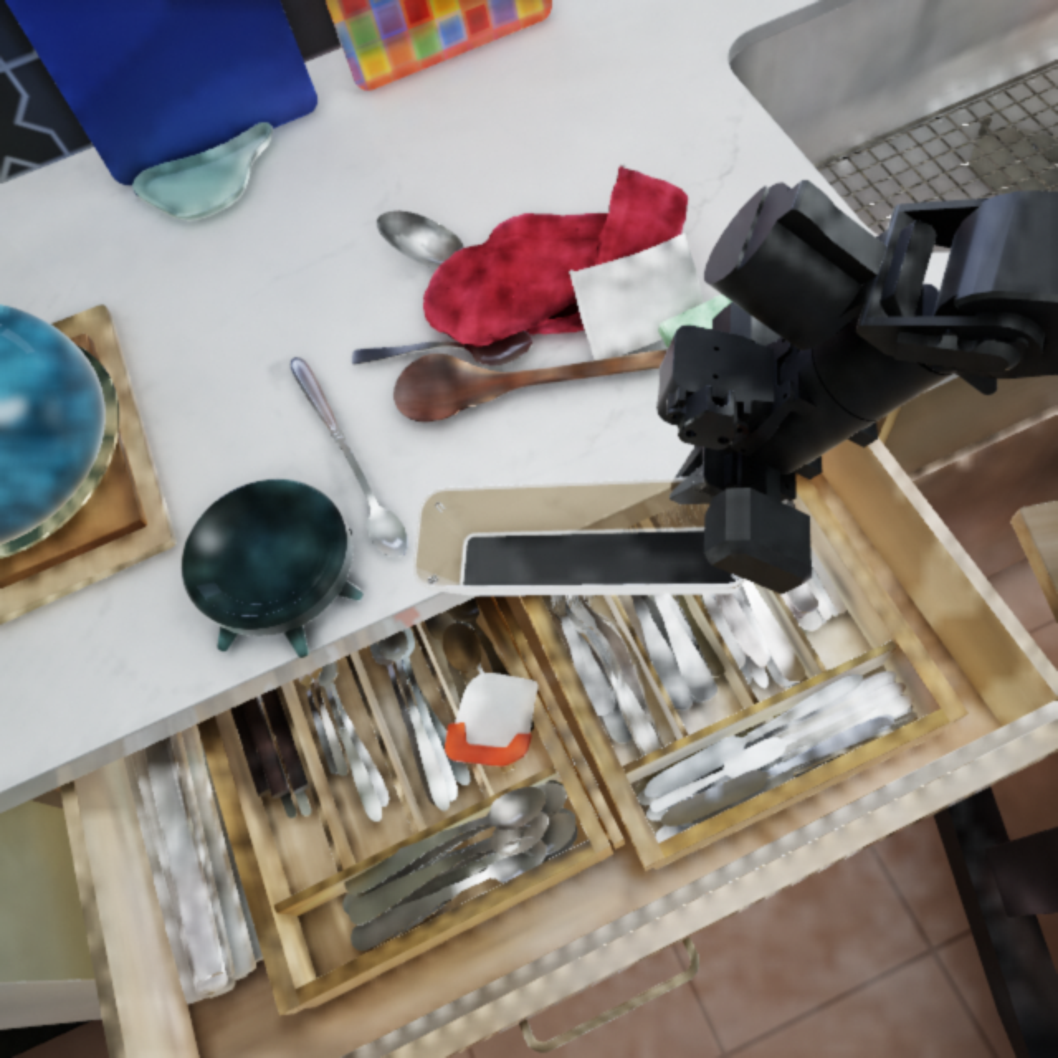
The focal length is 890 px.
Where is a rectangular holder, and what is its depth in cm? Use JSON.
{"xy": [490, 534], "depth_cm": 68.2}
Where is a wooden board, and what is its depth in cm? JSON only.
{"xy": [154, 531], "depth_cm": 72.8}
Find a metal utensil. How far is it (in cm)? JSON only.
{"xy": [387, 531], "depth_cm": 71.2}
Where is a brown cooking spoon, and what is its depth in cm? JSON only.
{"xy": [419, 399], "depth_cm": 75.8}
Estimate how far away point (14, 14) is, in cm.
79.6
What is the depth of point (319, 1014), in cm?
75.6
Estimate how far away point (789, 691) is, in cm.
76.7
